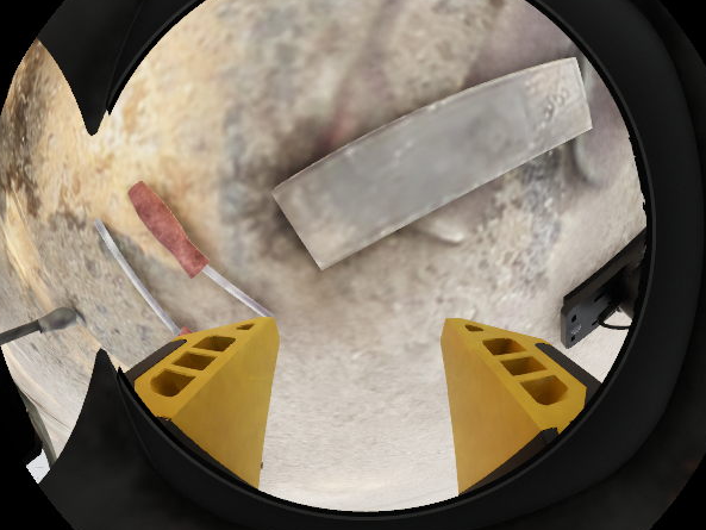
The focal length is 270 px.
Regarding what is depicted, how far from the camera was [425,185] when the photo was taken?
0.12m

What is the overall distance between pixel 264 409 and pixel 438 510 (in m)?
0.09

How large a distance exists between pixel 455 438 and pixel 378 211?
0.344ft

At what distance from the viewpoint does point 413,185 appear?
0.12 metres

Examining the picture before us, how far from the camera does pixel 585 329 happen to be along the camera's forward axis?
0.20m

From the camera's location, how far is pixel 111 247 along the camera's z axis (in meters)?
0.14

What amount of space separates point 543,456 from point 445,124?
130mm

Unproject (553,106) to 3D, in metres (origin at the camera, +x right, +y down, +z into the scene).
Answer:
(0.110, -0.087, 0.103)

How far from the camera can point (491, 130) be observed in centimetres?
11.1

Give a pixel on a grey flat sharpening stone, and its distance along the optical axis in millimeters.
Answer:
[418,144], 115 millimeters

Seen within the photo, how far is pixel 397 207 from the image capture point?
5.13 inches

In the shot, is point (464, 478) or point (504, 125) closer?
point (464, 478)

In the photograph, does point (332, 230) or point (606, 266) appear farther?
point (606, 266)

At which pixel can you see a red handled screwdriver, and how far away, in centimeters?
(112, 249), 13.6 centimeters

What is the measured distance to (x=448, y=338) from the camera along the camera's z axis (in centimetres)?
9.1

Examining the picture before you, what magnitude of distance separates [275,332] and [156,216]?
0.10 meters

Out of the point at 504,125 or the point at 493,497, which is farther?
the point at 504,125

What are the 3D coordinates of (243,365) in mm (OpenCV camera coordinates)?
(-32, 29, 72)

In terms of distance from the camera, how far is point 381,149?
0.12m
